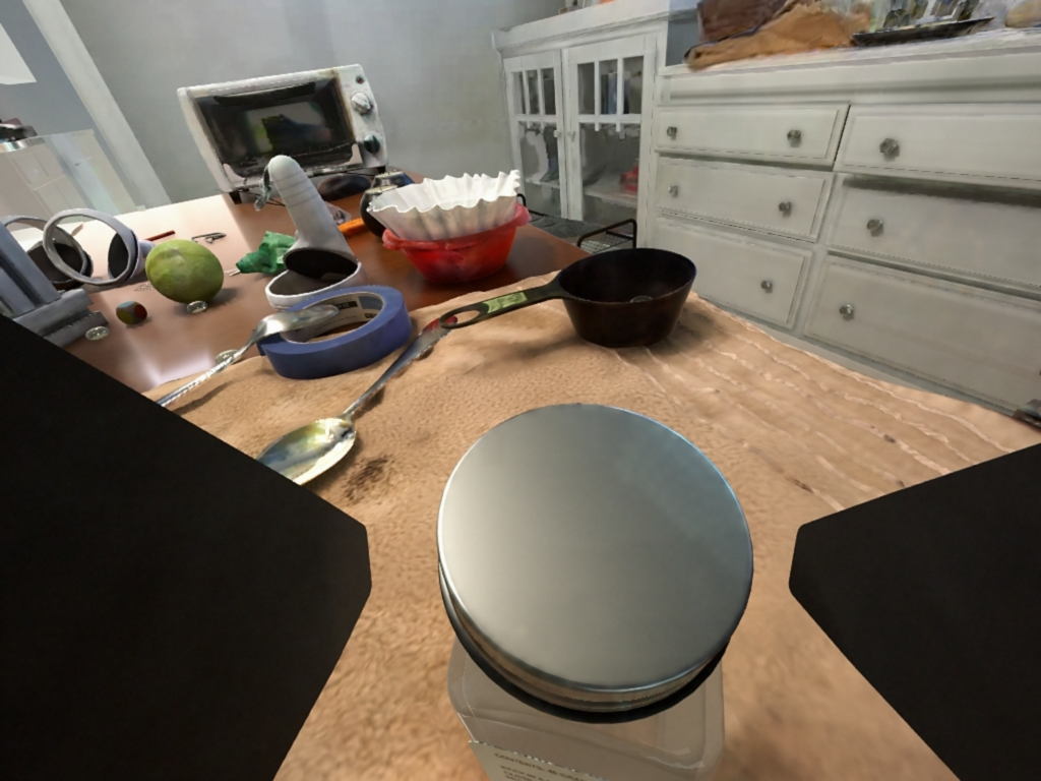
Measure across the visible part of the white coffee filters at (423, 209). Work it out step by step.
Physical span ~ 13.0 cm
Edges: (373, 216), (516, 197)
Span in the image = sqrt((516 - 373)**2 + (216 - 197)**2) = 144 px
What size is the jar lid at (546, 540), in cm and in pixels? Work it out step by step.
Physical span ~ 3.9 cm
Edges: (443, 490), (733, 632)
Span in the image = sqrt((733 - 443)**2 + (632 - 490)**2) = 323 px
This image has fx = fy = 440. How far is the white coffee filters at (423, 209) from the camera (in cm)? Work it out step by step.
Distance = focal length * physical span / span in the image = 440 * 13.0 / 144 = 39.7 cm
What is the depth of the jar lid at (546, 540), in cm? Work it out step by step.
Distance = focal length * physical span / span in the image = 440 * 3.9 / 323 = 5.3 cm
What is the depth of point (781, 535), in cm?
16.9
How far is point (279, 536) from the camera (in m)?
0.044
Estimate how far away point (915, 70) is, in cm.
101.5
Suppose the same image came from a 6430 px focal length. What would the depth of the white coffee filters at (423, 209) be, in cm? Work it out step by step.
Distance = focal length * physical span / span in the image = 6430 * 13.0 / 144 = 580.5 cm
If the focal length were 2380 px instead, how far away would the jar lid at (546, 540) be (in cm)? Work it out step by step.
Distance = focal length * physical span / span in the image = 2380 * 3.9 / 323 = 28.7 cm
